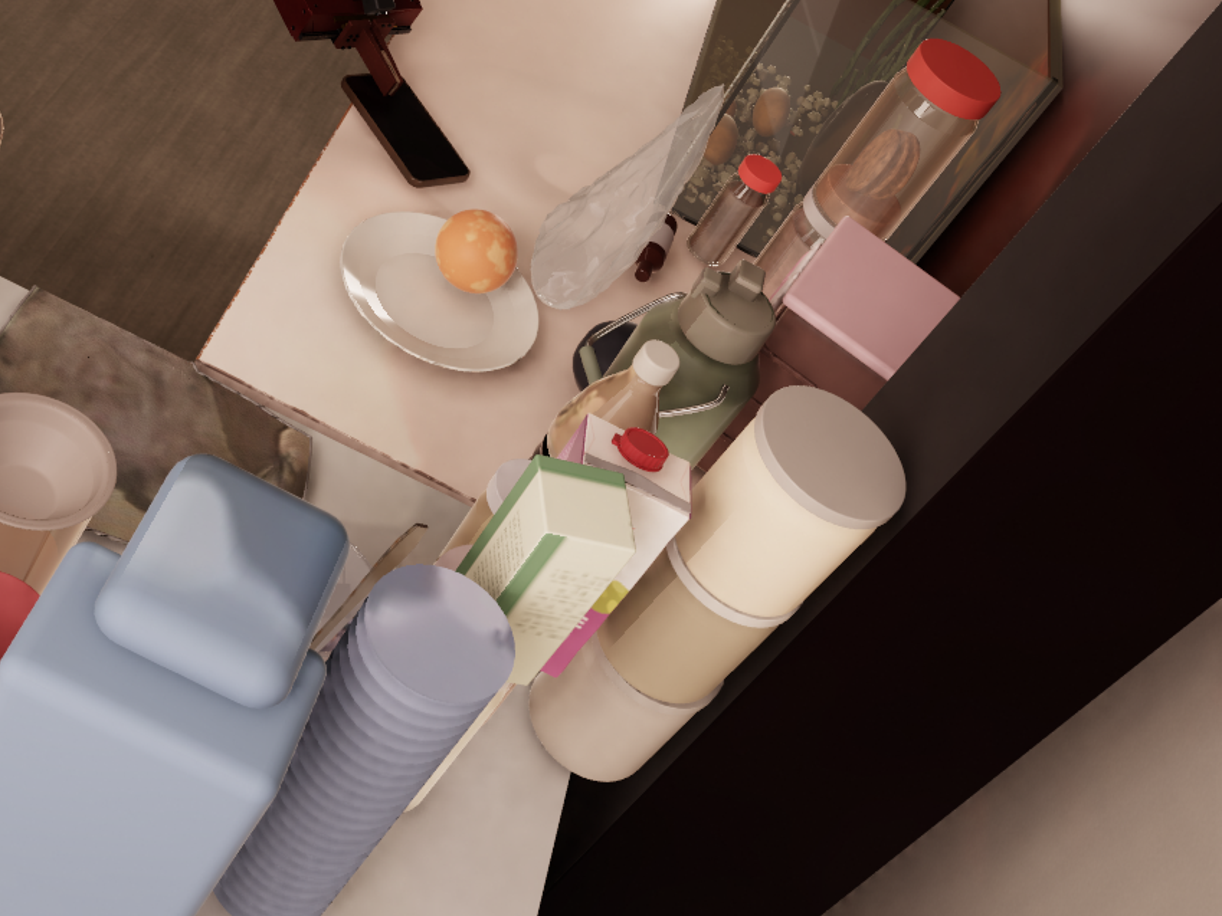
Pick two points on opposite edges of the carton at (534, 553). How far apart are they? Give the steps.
True size ≈ 7.9 cm
Edges: (492, 519), (595, 602)
Size in pixels = √((595 − 492)² + (602 − 519)²) = 132 px
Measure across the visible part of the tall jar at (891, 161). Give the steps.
True size ≈ 8.9 cm
Edges: (852, 133), (928, 189)
Size in pixels = √((928 − 852)² + (189 − 133)²) = 94 px
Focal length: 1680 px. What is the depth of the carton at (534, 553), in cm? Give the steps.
Distance = focal length × true size / size in pixels = 1680 × 7.9 / 132 = 100.5 cm
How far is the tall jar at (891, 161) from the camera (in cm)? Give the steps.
Distance = focal length × true size / size in pixels = 1680 × 8.9 / 94 = 159.1 cm
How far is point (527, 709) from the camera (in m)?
1.269
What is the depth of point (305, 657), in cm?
84.5
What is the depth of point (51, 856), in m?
0.869
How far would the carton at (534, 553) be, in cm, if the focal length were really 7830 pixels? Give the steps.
Distance = focal length × true size / size in pixels = 7830 × 7.9 / 132 = 468.6 cm
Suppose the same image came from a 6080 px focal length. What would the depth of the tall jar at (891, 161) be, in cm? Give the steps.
Distance = focal length × true size / size in pixels = 6080 × 8.9 / 94 = 575.7 cm
